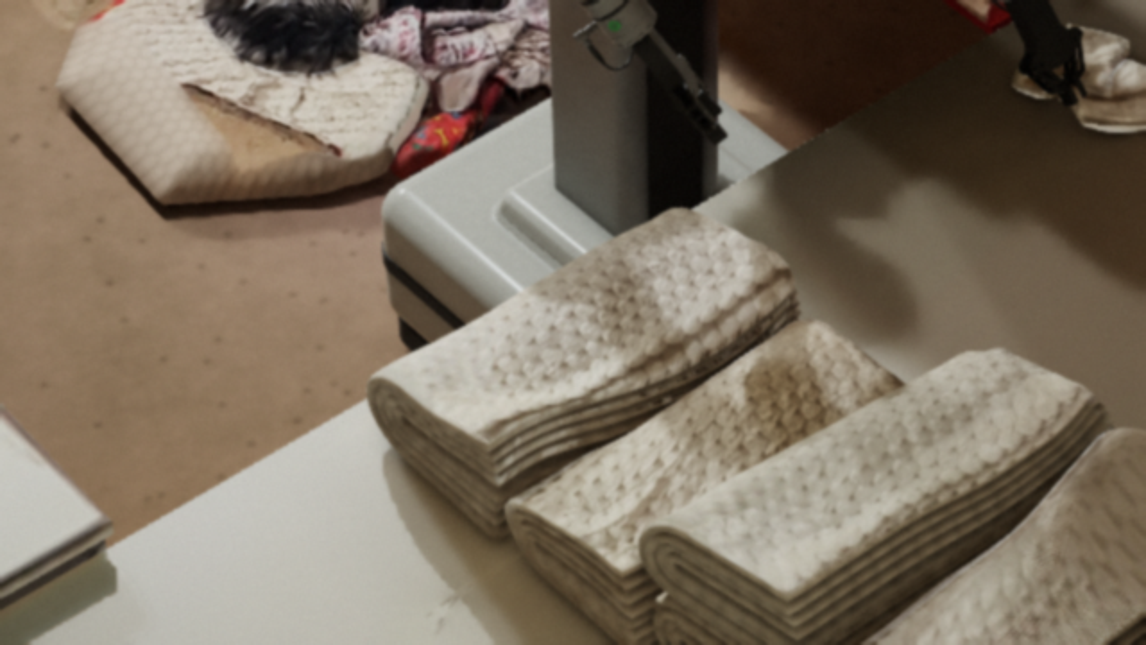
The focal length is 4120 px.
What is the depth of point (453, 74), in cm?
601.8
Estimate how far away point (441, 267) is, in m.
5.512
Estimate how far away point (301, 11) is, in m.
6.026
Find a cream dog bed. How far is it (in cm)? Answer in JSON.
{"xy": [290, 135], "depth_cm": 596.7}
